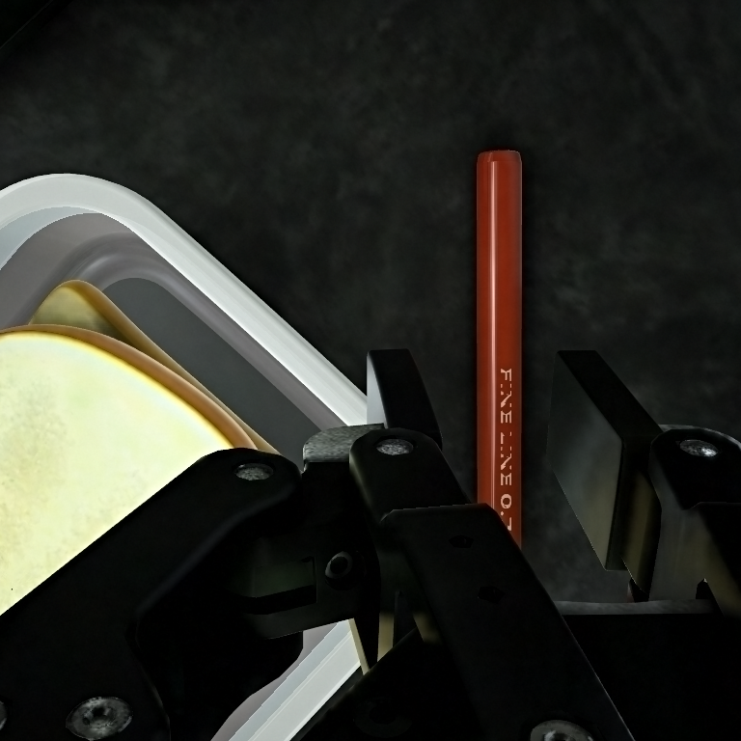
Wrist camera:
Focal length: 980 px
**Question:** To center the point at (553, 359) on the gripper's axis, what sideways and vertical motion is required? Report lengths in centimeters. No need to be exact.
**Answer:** right: 4; down: 3

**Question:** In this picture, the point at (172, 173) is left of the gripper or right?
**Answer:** left

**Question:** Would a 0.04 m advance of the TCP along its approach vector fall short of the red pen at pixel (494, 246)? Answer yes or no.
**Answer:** yes

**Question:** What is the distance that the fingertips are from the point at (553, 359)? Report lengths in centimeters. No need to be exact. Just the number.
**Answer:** 11

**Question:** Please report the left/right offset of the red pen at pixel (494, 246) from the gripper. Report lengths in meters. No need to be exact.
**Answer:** right: 0.02

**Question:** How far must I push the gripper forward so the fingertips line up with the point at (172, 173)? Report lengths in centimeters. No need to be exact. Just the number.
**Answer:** 12

